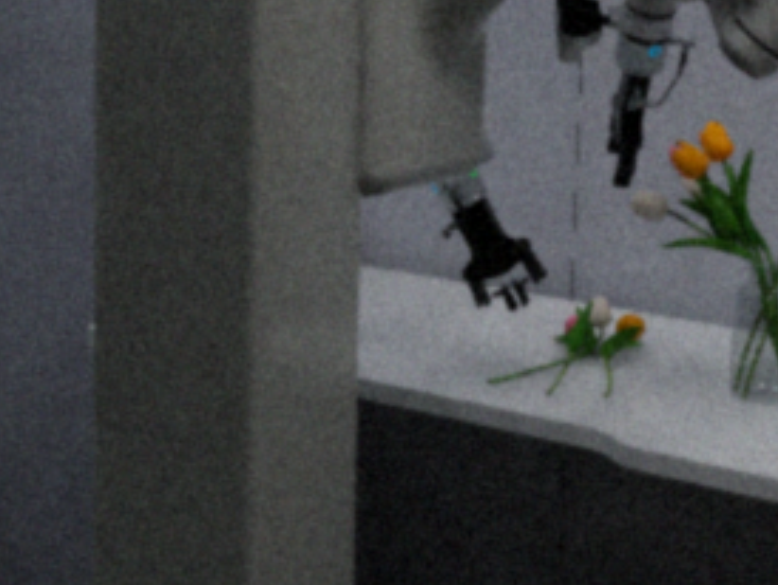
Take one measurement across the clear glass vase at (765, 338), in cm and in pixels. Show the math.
True size ≈ 17.2 cm
Edges: (765, 258), (765, 405)
Size in the image = 405 − 258 = 147 px
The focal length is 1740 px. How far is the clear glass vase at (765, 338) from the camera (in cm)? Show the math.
Distance = focal length × true size / size in the image = 1740 × 17.2 / 147 = 203.6 cm
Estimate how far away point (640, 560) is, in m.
2.56
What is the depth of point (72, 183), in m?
2.59
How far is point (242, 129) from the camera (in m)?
1.55
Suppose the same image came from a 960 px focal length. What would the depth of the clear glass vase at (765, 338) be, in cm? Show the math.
Distance = focal length × true size / size in the image = 960 × 17.2 / 147 = 112.3 cm
